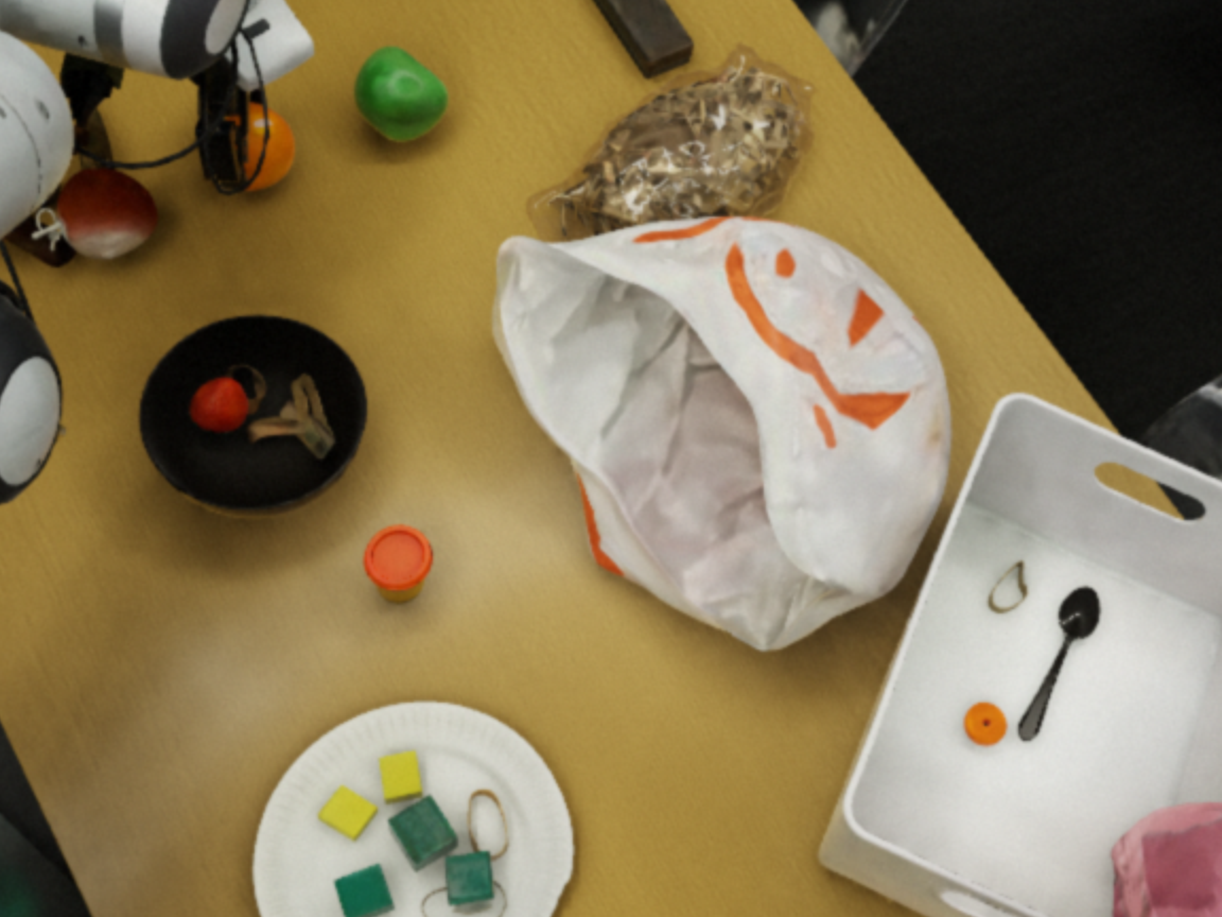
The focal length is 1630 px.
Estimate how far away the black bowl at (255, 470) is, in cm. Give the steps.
Real size ≈ 17.1 cm
Opposite edges: (140, 416), (367, 416)
Apparent size = 367 - 140 = 227 px
Distance from the camera = focal length · real size / apparent size = 1630 · 17.1 / 227 = 122.8 cm
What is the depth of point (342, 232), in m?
1.434
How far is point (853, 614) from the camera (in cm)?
135.0
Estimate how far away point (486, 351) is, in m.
1.404
